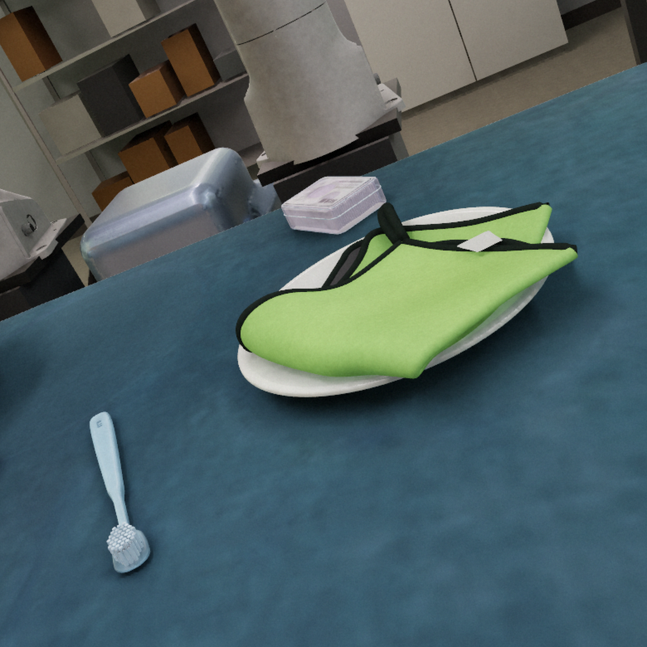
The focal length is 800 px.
<question>If you measured from the camera, would the clear purple box at pixel <316, 205> or the light blue toothbrush at pixel <128, 550> be closer?</question>
<answer>the light blue toothbrush</answer>
<question>From where the camera sits, does the surface at <536, 550> lie nearer than the surface at <420, 191>?</question>
<answer>yes</answer>
<question>Tell which is farther away: the surface at <635, 75> or the green folded cloth at pixel <386, 328>.</question>
<answer>the surface at <635, 75></answer>
